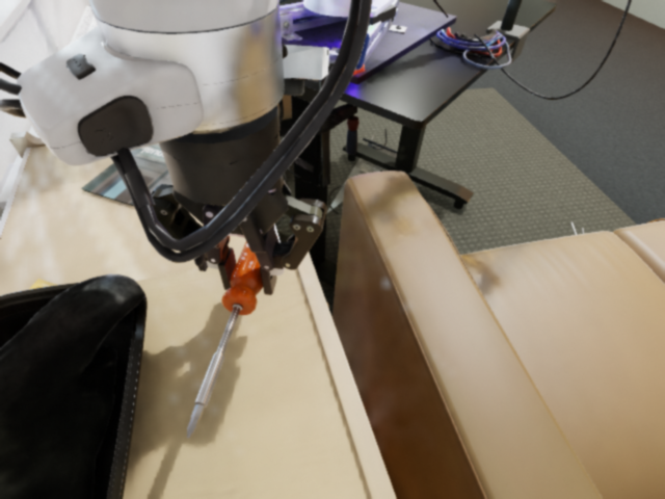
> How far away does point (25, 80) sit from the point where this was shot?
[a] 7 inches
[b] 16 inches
a
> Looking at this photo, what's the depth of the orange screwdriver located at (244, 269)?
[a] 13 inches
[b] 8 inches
a
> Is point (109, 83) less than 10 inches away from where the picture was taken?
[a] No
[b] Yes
b
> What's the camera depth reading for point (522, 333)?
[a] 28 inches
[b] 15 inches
a
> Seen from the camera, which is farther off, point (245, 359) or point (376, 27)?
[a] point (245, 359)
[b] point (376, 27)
b
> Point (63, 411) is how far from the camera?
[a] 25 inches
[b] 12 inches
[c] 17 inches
b
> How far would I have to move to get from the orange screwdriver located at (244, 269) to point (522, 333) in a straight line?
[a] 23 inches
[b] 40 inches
a
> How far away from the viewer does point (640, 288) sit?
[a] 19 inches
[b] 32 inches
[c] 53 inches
b
